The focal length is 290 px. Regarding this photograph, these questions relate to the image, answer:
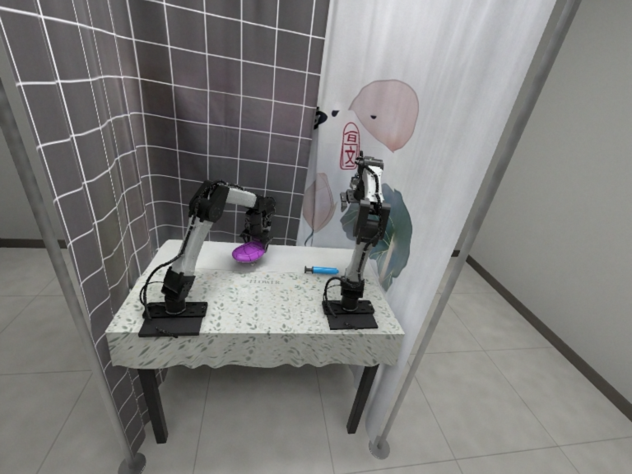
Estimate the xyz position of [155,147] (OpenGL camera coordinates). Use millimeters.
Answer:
(-660, 366, -1208)

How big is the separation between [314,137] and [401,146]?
0.367m

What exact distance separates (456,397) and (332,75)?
181.5 centimetres

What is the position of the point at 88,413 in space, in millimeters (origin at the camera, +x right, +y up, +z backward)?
(-1073, -832, -1389)

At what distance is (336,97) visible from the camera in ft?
3.934

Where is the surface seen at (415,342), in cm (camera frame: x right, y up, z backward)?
(68.8, -72.8, -202.7)

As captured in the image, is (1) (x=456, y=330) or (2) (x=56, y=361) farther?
(1) (x=456, y=330)

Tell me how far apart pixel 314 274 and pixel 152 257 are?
0.724 meters

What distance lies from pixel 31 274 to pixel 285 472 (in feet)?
7.360

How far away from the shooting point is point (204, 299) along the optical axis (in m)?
1.102

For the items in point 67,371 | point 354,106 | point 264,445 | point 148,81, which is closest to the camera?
point 148,81

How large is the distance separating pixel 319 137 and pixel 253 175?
1.117 ft

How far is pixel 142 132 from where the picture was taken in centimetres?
116.9

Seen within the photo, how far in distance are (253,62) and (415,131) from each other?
66.6 centimetres

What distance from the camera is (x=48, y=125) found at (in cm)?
64.8

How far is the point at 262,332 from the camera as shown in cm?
99.7

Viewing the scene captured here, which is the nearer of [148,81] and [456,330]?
[148,81]

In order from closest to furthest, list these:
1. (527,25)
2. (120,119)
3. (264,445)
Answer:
(527,25), (120,119), (264,445)

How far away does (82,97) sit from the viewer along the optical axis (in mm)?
749

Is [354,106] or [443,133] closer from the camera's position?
[443,133]

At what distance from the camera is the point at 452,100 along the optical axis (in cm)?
89.7

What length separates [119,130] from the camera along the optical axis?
1004 mm

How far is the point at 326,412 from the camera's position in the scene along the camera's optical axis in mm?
1532
